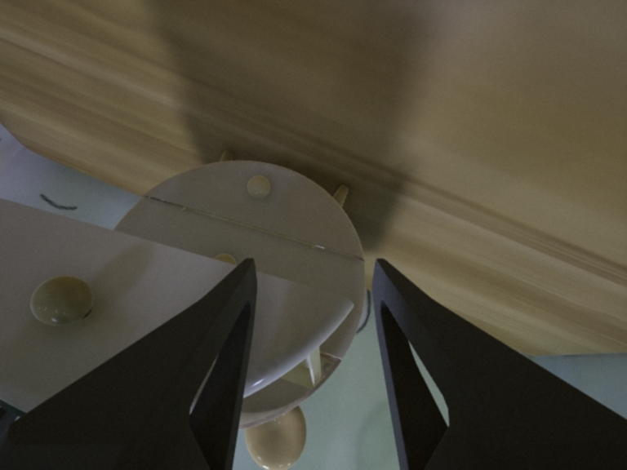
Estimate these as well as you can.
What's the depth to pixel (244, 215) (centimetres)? 28.0 centimetres
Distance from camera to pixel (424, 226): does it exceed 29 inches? no
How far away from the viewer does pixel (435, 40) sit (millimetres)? 183 millimetres
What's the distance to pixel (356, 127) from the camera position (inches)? 10.2 inches
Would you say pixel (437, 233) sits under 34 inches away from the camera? yes
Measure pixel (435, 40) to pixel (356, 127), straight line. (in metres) 0.088 metres
